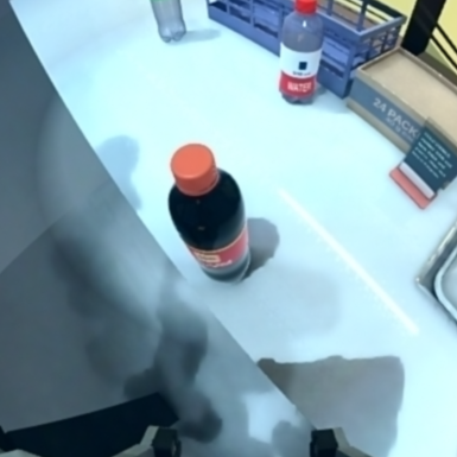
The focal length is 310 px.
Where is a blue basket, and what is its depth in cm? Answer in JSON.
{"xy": [266, 5], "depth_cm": 64.9}
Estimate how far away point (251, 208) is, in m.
0.43
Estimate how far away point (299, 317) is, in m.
0.38
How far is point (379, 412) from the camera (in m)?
0.32
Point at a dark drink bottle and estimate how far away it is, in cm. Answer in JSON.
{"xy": [215, 247], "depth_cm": 25.4}
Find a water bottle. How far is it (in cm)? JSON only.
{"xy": [304, 52], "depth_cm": 39.4}
